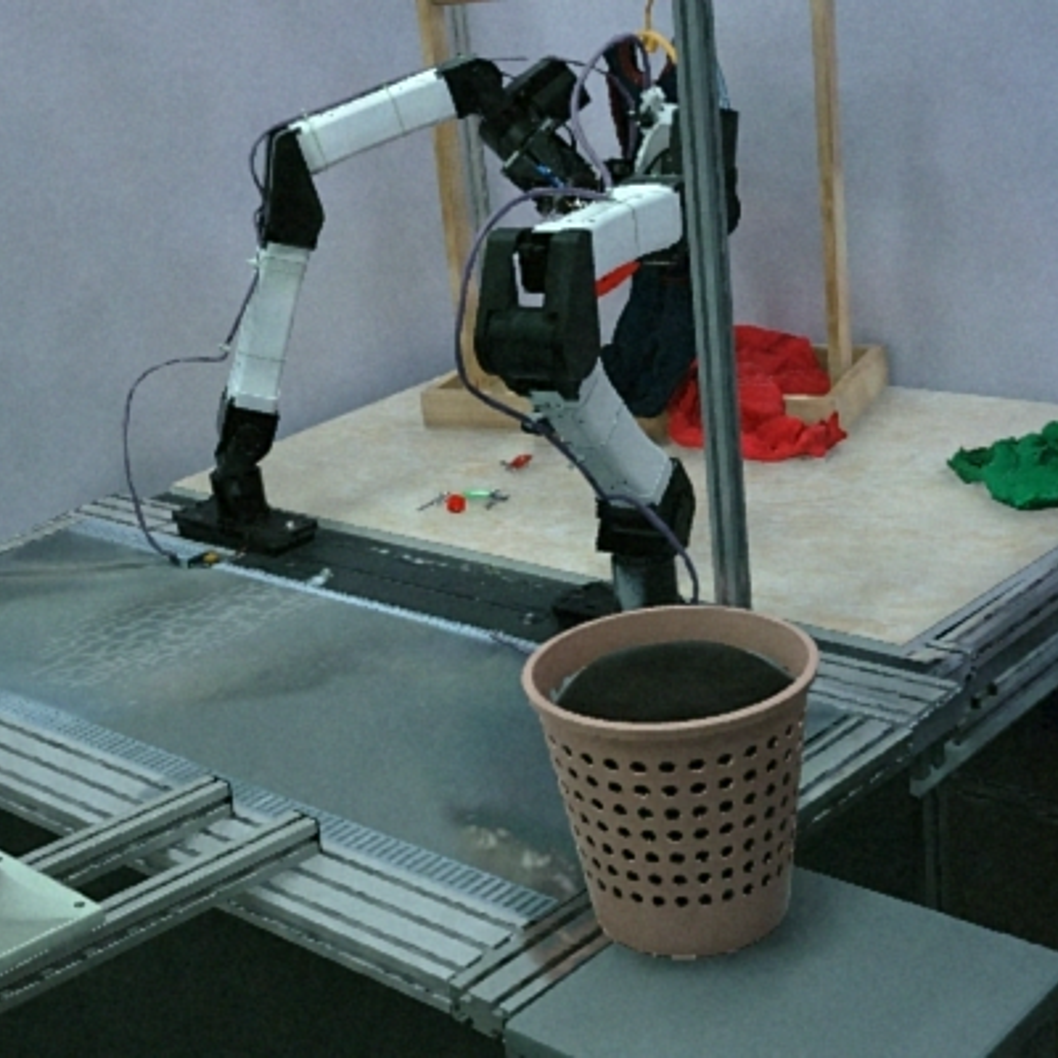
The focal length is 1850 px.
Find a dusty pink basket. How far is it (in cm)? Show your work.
Pixel: (718, 932)
Endpoints: (670, 606), (670, 956)
Size in the image = 956 − 606 = 350 px
True size ≈ 25.4 cm
Distance from the camera = focal length × true size / size in the image = 1850 × 25.4 / 350 = 134.3 cm
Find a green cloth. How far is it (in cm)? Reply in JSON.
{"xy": [1022, 477], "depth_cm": 198.7}
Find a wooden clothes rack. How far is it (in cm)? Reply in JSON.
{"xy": [842, 355], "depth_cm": 233.3}
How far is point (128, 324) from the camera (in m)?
2.449
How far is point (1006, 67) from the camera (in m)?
2.216
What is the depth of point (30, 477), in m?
2.368
